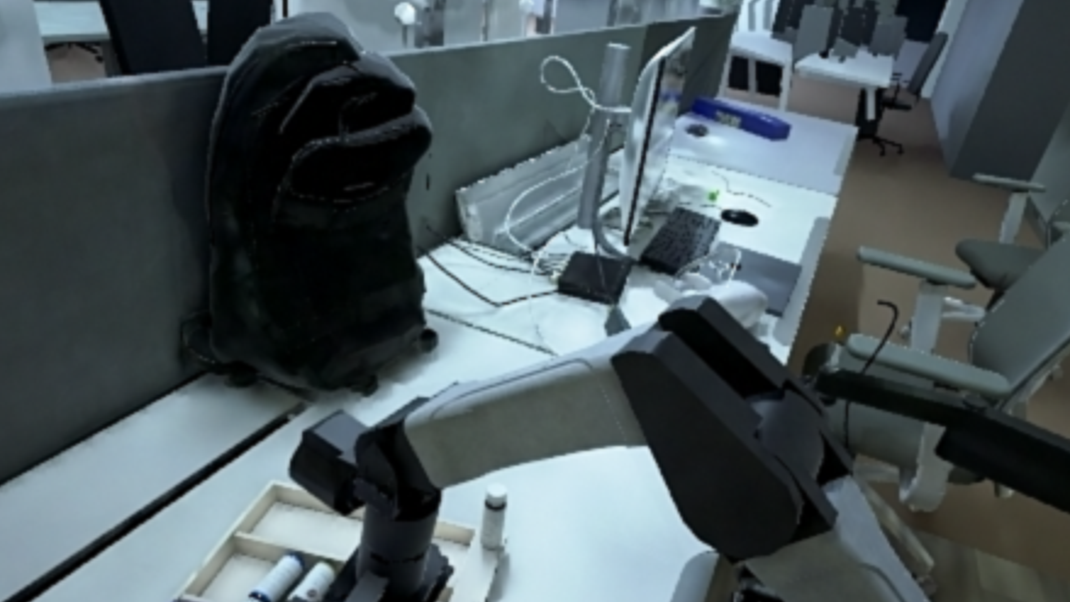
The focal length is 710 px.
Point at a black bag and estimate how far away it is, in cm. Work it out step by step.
Pixel: (288, 308)
Edges: (306, 387), (328, 12)
Size in the image = √((328 - 306)² + (387 - 12)²) = 376 px
True size ≈ 51.6 cm
Distance = focal length × true size / size in the image = 710 × 51.6 / 376 = 97.4 cm
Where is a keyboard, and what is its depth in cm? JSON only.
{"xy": [666, 249], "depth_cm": 166.2}
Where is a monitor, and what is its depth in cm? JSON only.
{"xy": [642, 142], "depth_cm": 135.8}
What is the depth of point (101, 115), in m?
0.772
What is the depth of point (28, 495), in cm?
78.4
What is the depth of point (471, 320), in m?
1.283
